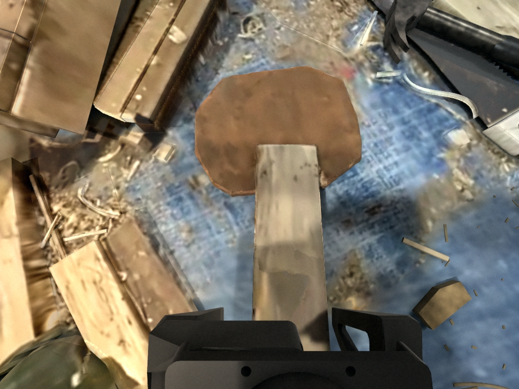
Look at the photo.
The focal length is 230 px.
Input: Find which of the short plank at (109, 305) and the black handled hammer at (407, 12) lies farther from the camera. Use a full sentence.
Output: Between the short plank at (109, 305) and the black handled hammer at (407, 12), the more distant from the lens is the black handled hammer.
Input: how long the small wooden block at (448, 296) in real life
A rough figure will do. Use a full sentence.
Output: Physically, the small wooden block at (448, 296) is about 6cm in length.
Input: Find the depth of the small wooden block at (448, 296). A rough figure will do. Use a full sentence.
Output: The small wooden block at (448, 296) lies at roughly 24cm from the camera.
